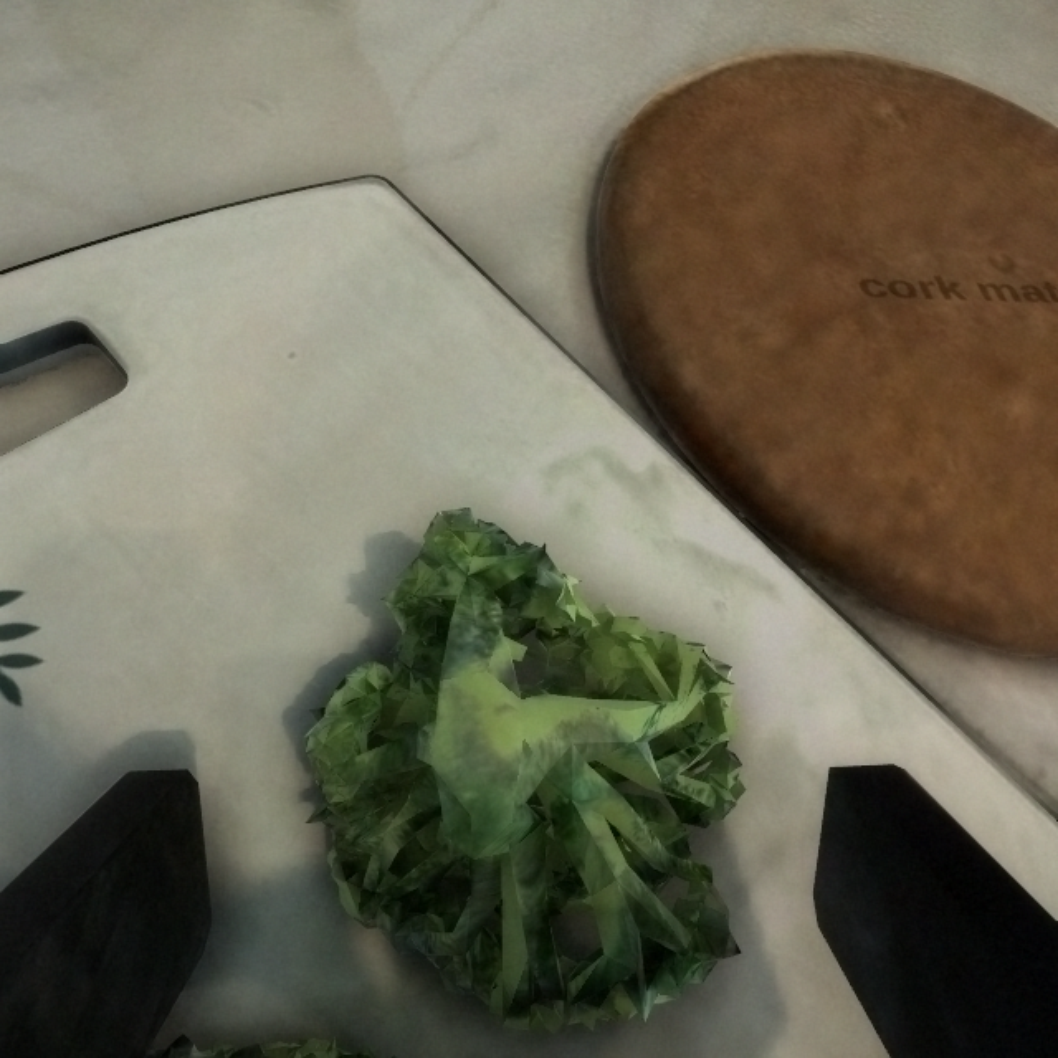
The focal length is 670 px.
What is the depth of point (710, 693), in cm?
9.1
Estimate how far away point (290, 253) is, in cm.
13.1
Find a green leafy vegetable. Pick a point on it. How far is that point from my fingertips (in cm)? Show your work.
Where the fingertips would meet: at (513, 812), depth: about 8.1 cm
Green leafy vegetable: at (600, 708), depth: about 7.2 cm
Forward = object depth - fingertip depth = 7.2 - 8.1 = -0.9 cm
Right of the fingertips: about 1.0 cm
Down from the fingertips: about -1.5 cm
Total distance = sqrt(forward^2 + right^2 + down^2) = sqrt((-0.9)^2 + 1.0^2 + (-1.5)^2) = 2.0 cm
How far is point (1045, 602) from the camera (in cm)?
13.1
